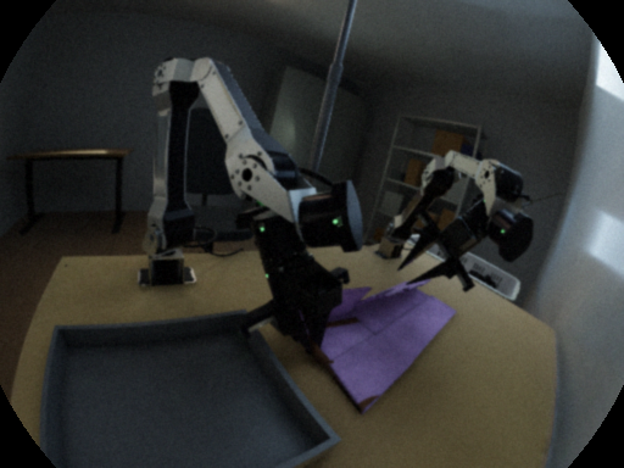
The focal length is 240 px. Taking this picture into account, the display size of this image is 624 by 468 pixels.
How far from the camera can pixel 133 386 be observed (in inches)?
7.06

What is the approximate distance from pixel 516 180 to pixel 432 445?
1.300 ft

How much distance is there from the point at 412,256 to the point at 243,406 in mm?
337

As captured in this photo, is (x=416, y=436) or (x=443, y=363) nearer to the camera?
(x=416, y=436)

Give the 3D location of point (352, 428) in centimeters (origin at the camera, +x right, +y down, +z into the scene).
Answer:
(4.8, 23.1, 21.5)

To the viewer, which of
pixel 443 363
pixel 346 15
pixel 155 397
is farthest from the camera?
pixel 346 15

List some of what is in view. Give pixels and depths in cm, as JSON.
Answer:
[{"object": "white laundry basket", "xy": [507, 285], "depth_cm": 93.7}]

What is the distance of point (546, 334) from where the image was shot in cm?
45.1

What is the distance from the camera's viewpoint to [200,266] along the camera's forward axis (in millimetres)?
473

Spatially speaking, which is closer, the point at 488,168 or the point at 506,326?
the point at 488,168

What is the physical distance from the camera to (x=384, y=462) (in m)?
0.170

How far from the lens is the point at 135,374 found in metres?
0.196

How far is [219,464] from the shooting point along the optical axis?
0.138 meters

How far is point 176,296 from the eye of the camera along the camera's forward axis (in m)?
0.360

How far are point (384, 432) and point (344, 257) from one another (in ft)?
1.724

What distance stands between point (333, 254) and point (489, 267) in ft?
3.138

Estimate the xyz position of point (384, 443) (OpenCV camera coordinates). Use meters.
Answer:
(0.085, 0.246, 0.196)

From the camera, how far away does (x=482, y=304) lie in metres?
0.593
